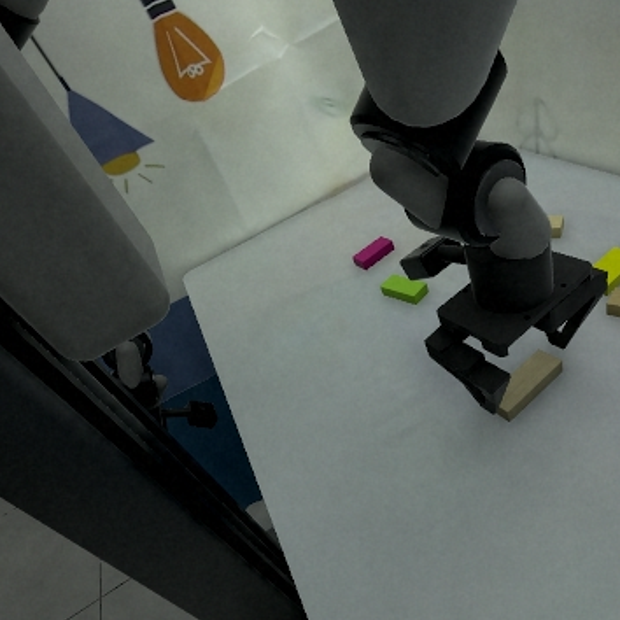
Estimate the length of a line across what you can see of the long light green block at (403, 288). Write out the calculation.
Physical size ≈ 5.7 cm
Edge pixels: (383, 282), (425, 295)
Size in the image = sqrt((425 - 383)^2 + (295 - 282)^2) = 44 px
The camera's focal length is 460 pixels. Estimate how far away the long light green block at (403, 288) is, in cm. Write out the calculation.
Distance from the camera = focal length * physical size / size in the image = 460 * 5.7 / 44 = 59.6 cm
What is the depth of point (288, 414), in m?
0.491
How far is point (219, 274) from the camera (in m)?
0.784
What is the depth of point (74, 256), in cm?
31.2
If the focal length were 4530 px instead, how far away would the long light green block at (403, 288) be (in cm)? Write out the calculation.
Distance from the camera = focal length * physical size / size in the image = 4530 * 5.7 / 44 = 586.8 cm
